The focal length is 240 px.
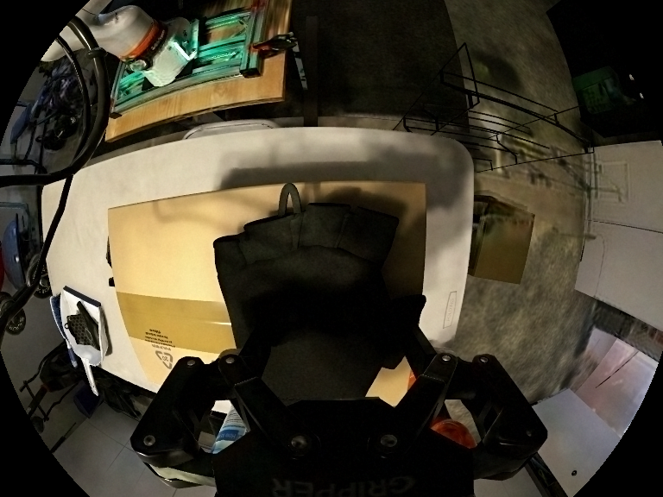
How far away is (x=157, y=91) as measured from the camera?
40.3 cm

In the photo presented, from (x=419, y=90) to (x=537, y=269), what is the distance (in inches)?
56.21

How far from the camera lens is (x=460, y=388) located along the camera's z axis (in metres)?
0.089

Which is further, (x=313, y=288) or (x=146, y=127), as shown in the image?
(x=146, y=127)

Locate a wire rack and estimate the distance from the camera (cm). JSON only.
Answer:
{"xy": [426, 111], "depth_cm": 64.1}

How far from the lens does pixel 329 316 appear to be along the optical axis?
14.1 centimetres

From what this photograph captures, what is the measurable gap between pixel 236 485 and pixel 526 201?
175.5 cm

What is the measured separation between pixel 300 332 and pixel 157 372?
17.8 centimetres

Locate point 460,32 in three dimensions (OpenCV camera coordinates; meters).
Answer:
(0.871, -1.459, 0.967)

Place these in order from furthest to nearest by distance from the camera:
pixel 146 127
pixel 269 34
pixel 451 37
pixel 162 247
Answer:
pixel 451 37 > pixel 146 127 > pixel 269 34 > pixel 162 247

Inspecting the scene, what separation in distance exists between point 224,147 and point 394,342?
372 millimetres

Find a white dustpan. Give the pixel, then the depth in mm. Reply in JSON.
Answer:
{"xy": [83, 350], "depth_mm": 393}

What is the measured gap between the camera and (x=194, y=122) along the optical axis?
1.793ft

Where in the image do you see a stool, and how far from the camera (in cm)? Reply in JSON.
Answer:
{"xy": [497, 261], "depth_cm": 98.0}

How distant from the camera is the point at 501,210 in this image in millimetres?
932

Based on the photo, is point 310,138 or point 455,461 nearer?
point 455,461

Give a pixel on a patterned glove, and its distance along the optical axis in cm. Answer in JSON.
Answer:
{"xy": [87, 328], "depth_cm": 39.4}

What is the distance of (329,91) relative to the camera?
3.549 feet

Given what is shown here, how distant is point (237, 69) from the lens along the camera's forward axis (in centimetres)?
40.3

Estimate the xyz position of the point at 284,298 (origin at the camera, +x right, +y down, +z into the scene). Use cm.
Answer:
(-2.8, 2.9, 13.7)

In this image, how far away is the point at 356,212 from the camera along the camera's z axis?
0.124 m
